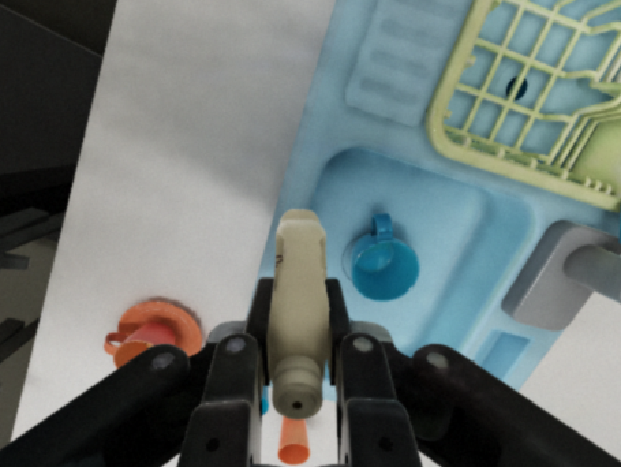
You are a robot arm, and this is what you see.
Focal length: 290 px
Out of the blue cup at pixel column 377, row 271 and the cream toy soap bottle at pixel column 309, row 306, the one further from the camera is the blue cup.
The segment joining the orange cup at pixel column 291, row 437 and the blue cup at pixel column 377, row 271 has a length of 9.5 in.
When the grey toy faucet at pixel column 542, row 296 and the orange cup at pixel column 291, row 437 are compared by distance to the camera, the closer is the grey toy faucet.
Along the camera's viewing axis, the spot at pixel column 126, row 400 is 2.4 in out.
Of the spot at pixel column 315, row 124 and the spot at pixel column 576, row 404, the camera is closer to the spot at pixel column 315, row 124.
The actual distance between the spot at pixel column 44, row 332 and the spot at pixel column 126, row 400 is close to 15.9 in.
The distance separating the spot at pixel column 157, row 157 and the grey toy faucet at pixel column 542, row 296 is roughly 13.9 in.
Judging by eye, the spot at pixel column 279, row 11 is 9.9 in from the camera.
